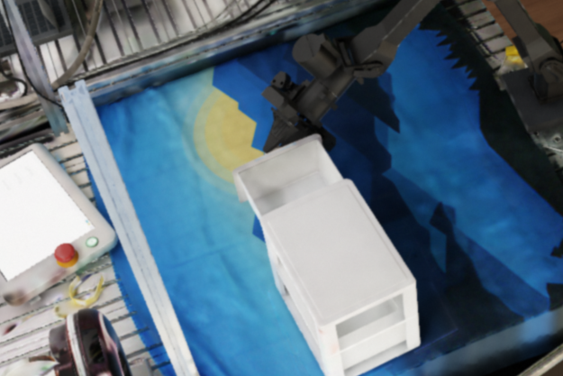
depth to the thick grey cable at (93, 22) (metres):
2.4
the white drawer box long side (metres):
0.4
